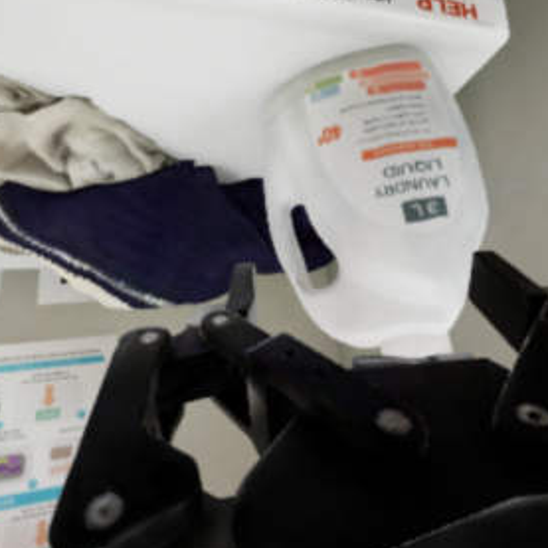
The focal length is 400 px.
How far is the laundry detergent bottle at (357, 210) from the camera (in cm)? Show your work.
Physical span ~ 18.0 cm
Edges: (269, 229), (484, 185)
Apparent span = sqrt((484 - 269)**2 + (229 - 185)**2) = 219 px
Depth = focal length * physical span / apparent span = 400 * 18.0 / 219 = 32.9 cm
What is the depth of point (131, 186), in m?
0.431
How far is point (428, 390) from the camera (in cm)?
8.9
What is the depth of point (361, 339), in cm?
30.6
